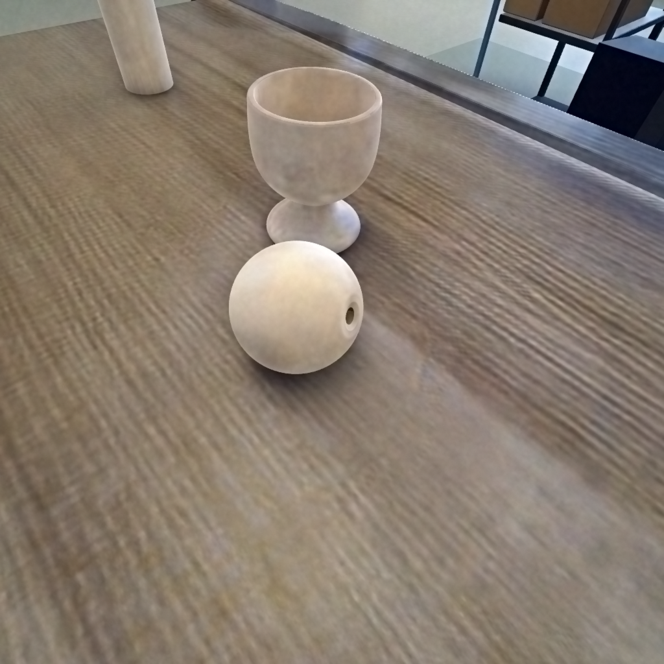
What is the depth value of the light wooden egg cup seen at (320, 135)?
approximately 0.134 metres
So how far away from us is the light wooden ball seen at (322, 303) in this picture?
approximately 0.114 metres
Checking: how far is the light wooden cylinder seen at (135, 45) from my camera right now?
approximately 0.246 metres
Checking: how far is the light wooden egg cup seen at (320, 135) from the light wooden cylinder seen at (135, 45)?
approximately 0.190 metres
